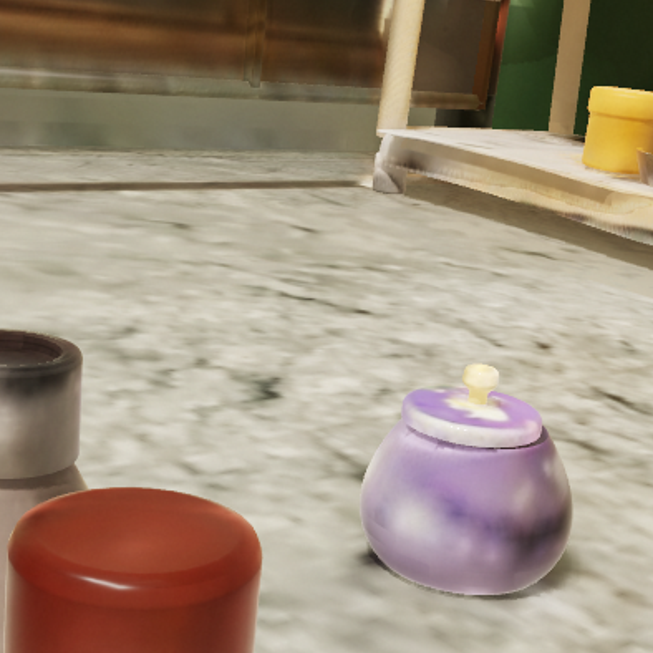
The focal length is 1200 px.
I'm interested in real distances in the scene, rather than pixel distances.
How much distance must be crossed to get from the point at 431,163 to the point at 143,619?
1.376 m

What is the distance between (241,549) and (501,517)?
12.66 inches

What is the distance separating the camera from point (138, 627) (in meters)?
0.157

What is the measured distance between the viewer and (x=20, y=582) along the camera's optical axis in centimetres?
16.2

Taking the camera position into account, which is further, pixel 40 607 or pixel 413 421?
pixel 413 421

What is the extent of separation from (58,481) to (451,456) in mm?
237

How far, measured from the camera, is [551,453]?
19.64 inches

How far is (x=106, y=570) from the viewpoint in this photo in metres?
0.158

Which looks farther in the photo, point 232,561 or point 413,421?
point 413,421

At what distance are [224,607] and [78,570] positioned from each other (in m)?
0.020

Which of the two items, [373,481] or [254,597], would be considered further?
[373,481]

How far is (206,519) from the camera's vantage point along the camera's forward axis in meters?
0.177

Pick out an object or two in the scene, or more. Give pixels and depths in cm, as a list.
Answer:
- small purple jar [484, 522]: 47.6 cm

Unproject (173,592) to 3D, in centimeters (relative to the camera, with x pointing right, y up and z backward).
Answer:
(-2.0, -3.5, -15.8)

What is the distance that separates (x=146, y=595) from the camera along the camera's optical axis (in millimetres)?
156

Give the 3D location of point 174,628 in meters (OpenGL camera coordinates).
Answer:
(-0.020, -0.040, -0.158)

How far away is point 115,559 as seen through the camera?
0.531 ft

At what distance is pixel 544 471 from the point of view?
1.608ft
